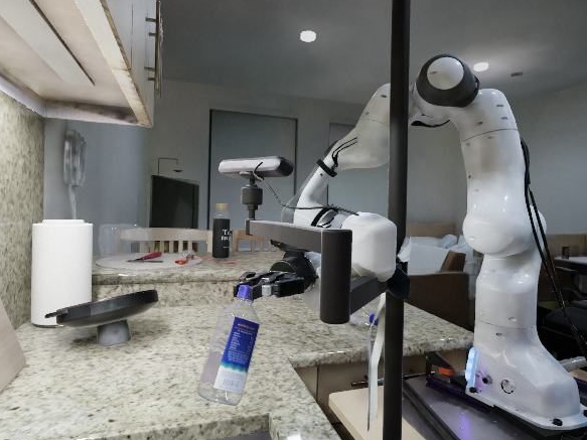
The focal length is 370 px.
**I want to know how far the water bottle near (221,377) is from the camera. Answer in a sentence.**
I'd estimate 556 mm.

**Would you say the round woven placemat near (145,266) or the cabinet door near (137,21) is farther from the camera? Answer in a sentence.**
The round woven placemat, it's more distant.

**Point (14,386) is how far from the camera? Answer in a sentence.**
It's 693 mm away.

